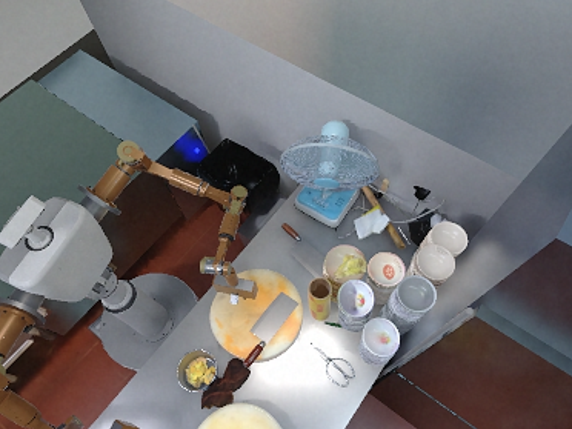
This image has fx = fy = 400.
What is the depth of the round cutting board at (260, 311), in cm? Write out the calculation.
True size ≈ 37.2 cm
Edges: (224, 348), (290, 282)
Size in the image = √((290 − 224)² + (348 − 282)²) = 93 px
Depth = focal length × true size / size in the image = 400 × 37.2 / 93 = 160.0 cm
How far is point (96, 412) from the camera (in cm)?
232.0
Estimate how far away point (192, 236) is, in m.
2.789
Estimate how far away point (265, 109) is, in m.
2.008
